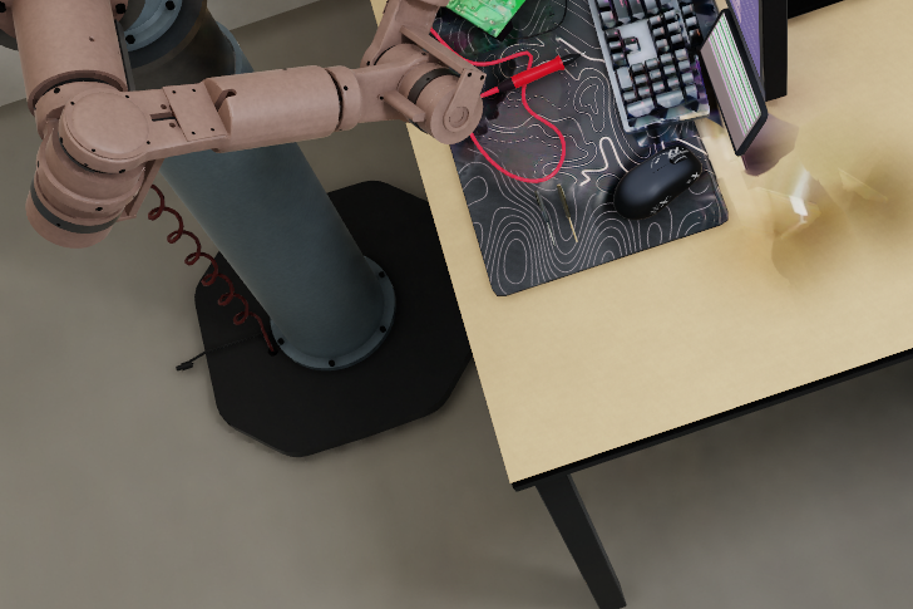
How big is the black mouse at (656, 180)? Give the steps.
True size: about 11.9 cm
Endpoints: (617, 213), (692, 152)
Apparent size = sqrt((692 - 617)^2 + (213 - 152)^2) = 97 px
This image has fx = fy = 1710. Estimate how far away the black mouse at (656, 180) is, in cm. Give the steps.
Depth = focal length * true size / apparent size = 1710 * 11.9 / 97 = 209.8 cm
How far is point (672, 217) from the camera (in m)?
2.070
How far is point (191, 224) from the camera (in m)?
2.998
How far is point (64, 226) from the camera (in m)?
1.615
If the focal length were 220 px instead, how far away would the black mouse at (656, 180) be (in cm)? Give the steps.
Depth = focal length * true size / apparent size = 220 * 11.9 / 97 = 27.0 cm
